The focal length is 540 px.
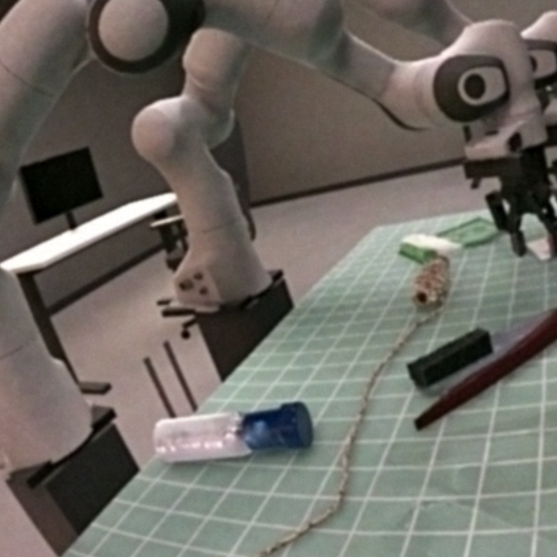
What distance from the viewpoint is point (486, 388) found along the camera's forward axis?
1.647 ft

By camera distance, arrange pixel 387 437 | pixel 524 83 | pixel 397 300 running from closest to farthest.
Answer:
pixel 387 437
pixel 524 83
pixel 397 300

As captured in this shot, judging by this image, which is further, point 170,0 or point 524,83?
point 524,83

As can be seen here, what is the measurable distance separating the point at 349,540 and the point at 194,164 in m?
0.71

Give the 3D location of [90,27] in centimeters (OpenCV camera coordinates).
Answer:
(-19.0, -22.6, 45.8)

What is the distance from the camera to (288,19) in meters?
0.52

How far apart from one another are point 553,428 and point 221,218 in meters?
0.71

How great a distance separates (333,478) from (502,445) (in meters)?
0.15

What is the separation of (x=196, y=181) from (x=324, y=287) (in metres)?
0.29

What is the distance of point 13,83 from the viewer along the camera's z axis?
506 mm

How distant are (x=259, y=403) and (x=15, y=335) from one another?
308 mm

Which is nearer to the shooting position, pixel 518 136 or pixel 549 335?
pixel 549 335

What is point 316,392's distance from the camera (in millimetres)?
622

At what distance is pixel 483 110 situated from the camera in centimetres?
60.2

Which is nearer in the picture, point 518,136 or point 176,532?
point 176,532

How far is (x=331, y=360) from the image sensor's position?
0.69 meters

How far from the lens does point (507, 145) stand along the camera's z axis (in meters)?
0.61

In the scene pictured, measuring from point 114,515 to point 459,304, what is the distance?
1.667ft

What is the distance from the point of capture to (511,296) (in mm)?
671

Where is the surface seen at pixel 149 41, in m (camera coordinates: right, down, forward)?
(-0.129, -0.213, 0.465)

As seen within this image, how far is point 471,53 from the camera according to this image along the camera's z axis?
0.60 meters

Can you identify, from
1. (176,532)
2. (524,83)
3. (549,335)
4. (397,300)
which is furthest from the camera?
(397,300)

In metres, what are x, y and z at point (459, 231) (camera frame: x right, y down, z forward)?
(0.345, -0.087, 0.990)
